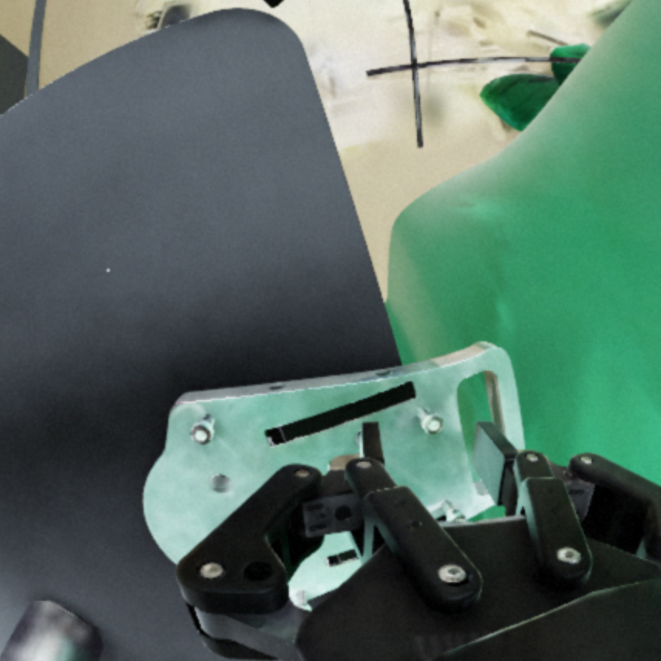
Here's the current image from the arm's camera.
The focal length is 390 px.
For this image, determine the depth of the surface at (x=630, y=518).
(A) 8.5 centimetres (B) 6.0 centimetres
A
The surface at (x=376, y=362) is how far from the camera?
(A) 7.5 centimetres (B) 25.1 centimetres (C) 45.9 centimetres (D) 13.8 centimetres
B
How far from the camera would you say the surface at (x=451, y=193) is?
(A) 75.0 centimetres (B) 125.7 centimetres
A
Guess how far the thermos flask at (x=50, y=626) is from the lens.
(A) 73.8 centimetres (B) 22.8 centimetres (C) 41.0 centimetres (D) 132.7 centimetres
B
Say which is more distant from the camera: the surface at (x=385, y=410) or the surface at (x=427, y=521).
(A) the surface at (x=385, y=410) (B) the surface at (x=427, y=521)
A
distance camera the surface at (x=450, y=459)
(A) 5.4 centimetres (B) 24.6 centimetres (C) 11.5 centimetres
B
